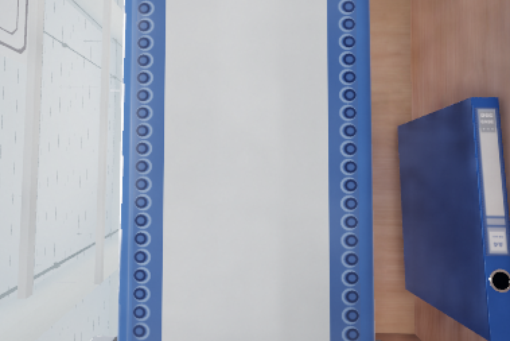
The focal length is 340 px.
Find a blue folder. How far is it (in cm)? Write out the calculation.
Pixel: (459, 219)
Edges: (444, 107), (463, 324)
Size in the image = √((463 − 444)² + (324 − 107)²) = 218 px
True size ≈ 31.3 cm
Depth = focal length × true size / size in the image = 340 × 31.3 / 218 = 48.8 cm
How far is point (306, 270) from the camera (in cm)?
4.8
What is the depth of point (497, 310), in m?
0.427
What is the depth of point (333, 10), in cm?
4.9
